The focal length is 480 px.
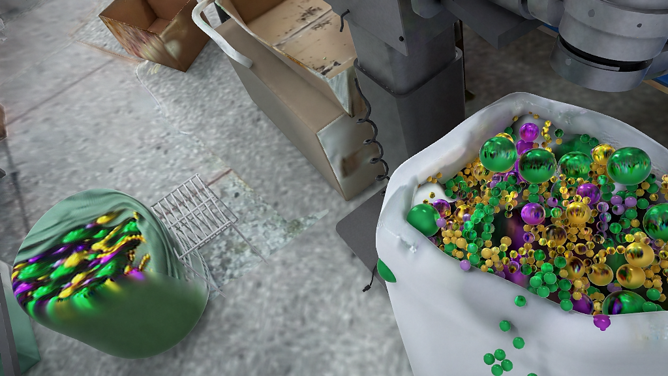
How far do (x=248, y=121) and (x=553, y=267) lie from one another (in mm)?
1630

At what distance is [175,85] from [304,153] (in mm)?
922

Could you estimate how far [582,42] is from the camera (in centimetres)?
45.7

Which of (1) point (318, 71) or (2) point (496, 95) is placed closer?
(1) point (318, 71)

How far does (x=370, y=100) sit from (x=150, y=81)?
1.74m

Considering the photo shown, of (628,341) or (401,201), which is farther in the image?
(401,201)

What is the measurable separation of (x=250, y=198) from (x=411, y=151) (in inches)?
37.09

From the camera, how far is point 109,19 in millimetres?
2330

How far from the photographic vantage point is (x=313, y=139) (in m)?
1.44

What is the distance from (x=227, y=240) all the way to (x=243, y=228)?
7.3cm

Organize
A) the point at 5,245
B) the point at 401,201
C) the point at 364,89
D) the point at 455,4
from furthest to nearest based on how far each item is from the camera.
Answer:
the point at 5,245
the point at 364,89
the point at 401,201
the point at 455,4

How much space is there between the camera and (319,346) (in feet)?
4.65

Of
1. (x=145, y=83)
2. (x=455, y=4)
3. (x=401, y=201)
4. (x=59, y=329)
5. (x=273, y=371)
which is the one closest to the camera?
(x=455, y=4)

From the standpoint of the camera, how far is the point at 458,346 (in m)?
0.70

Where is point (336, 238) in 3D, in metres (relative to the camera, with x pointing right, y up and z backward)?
(0.010, -0.171, -1.605)

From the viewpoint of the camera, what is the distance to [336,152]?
1.46 meters

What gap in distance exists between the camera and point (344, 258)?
5.105 feet

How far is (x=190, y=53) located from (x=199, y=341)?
1.44m

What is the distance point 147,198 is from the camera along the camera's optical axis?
1.94 m

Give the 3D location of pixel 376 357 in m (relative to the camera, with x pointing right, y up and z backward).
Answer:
(0.120, -0.484, -1.358)

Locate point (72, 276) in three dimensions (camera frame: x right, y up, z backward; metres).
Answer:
(-0.673, -0.228, -1.224)

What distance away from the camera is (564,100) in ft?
5.48

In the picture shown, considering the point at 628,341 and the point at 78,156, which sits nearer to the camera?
the point at 628,341
